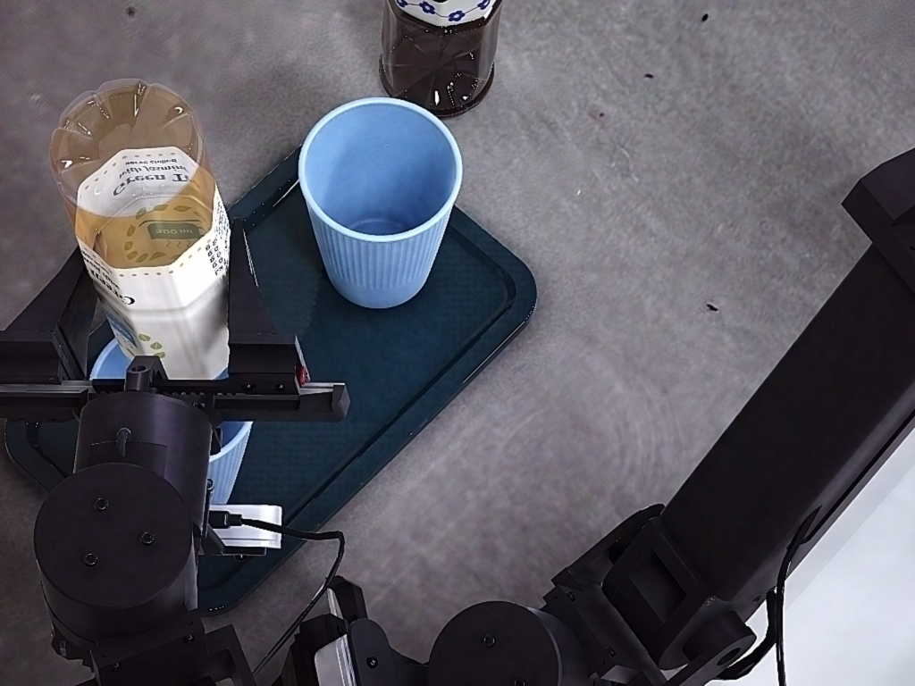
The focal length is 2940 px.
1. the blue cup at (375, 179) broader than 0.05 m
A: No
B: Yes
B
2. What depth does the camera see the blue cup at (375, 179) at?
A: 3.4 m
B: 1.6 m
B
